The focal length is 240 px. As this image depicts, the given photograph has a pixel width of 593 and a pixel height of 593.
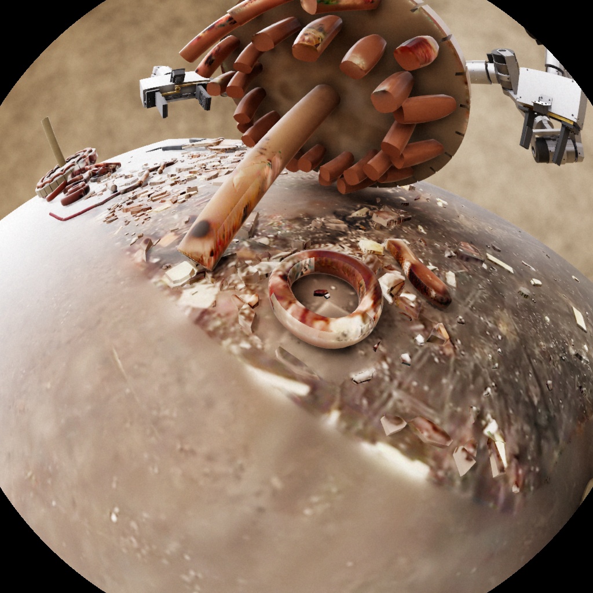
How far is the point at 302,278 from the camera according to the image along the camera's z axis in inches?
3.71

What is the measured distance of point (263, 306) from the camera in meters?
0.083

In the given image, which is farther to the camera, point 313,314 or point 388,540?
point 313,314

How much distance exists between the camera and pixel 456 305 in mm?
86

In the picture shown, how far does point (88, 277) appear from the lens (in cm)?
9.3

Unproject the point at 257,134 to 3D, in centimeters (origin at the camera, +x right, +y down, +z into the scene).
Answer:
(-2.4, -10.3, 12.9)

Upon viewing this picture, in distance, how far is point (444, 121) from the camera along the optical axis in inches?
3.17

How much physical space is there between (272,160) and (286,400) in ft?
0.290

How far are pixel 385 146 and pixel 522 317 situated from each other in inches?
4.10

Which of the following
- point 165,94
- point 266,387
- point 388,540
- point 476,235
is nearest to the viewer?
point 388,540

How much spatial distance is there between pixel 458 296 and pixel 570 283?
15.8 cm

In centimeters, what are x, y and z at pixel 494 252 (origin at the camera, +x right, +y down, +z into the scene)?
(13.2, -3.0, 12.3)

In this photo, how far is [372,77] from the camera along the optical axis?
0.079 meters

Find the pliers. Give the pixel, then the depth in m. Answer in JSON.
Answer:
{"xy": [208, 143], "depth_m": 0.296}

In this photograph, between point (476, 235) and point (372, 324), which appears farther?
point (476, 235)

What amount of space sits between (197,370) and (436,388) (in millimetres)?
70

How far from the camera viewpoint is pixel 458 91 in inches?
2.41

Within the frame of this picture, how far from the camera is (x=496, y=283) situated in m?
0.098

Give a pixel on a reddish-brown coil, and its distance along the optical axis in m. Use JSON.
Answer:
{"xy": [83, 190], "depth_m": 0.196}

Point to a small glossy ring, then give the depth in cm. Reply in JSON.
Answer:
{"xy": [342, 263], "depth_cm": 8.4}
